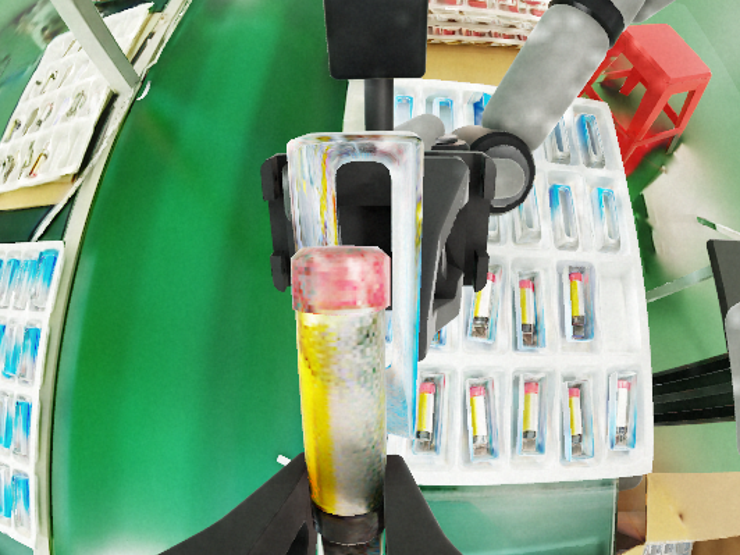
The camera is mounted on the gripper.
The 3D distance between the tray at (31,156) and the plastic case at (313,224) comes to 84.1 centimetres.
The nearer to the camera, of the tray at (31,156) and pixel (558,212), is pixel (558,212).
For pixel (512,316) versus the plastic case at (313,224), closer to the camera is the plastic case at (313,224).
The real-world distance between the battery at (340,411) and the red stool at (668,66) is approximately 147.4 centimetres.
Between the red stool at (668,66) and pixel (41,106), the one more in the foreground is pixel (41,106).
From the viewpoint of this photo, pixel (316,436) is 6.8 centimetres away.
